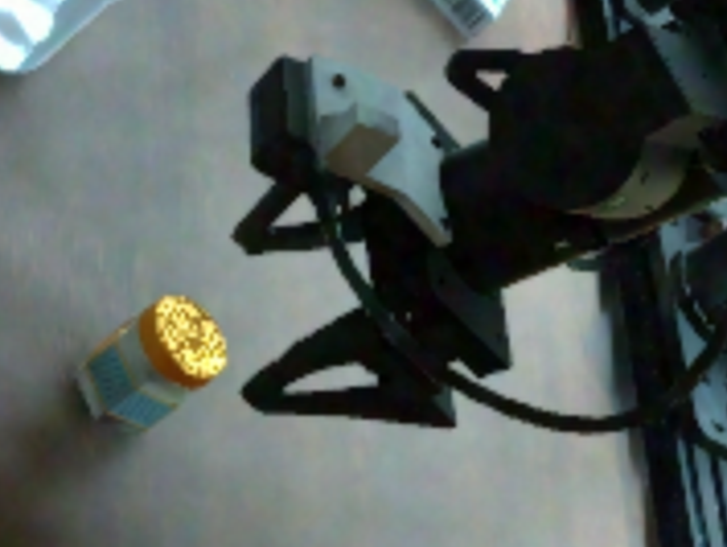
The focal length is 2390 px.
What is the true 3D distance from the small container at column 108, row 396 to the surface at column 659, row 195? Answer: 26 cm
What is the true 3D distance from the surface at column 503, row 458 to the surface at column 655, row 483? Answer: 12 cm
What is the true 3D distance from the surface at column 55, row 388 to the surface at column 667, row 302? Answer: 44 cm
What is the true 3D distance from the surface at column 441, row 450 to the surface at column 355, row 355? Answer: 26 cm
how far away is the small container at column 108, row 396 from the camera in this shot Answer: 97 cm
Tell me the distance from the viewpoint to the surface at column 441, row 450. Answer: 114 cm
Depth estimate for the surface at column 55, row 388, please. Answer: 98 cm
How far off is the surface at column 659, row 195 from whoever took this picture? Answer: 84 cm
